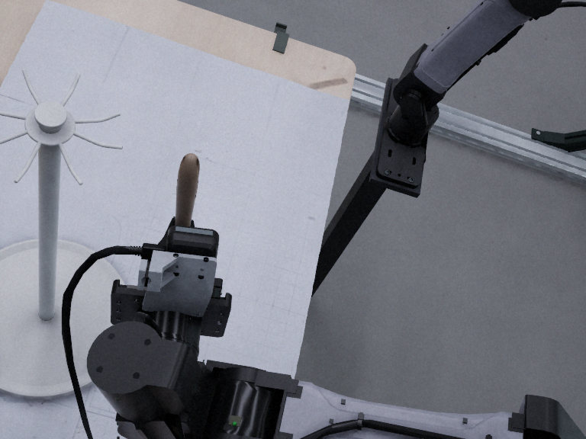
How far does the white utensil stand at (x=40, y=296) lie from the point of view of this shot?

Approx. 91.5 cm.

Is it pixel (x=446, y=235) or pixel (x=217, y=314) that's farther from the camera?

Pixel (x=446, y=235).

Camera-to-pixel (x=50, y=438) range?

Approx. 92.1 cm.

